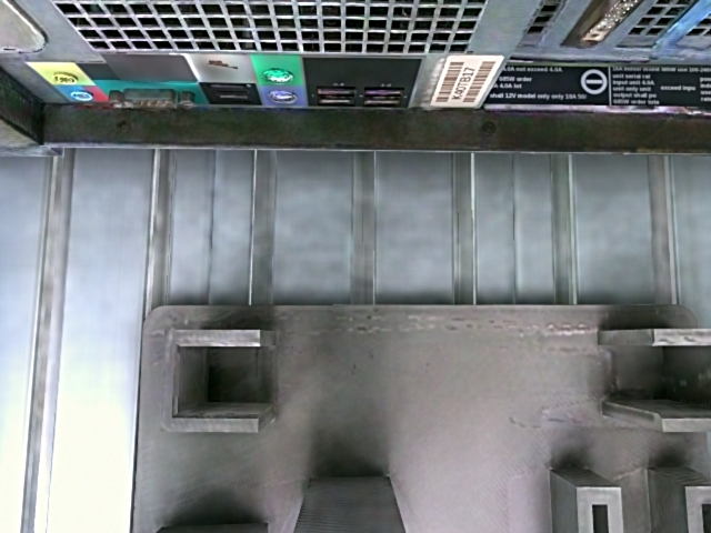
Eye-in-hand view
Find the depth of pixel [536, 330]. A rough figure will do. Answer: approx. 9 inches
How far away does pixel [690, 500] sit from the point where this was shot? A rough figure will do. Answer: approx. 7 inches
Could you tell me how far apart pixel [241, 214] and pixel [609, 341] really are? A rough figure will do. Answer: approx. 6 inches
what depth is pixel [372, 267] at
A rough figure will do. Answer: approx. 9 inches
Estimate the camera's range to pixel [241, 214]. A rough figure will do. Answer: approx. 9 inches
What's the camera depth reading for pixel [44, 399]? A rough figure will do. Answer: approx. 9 inches
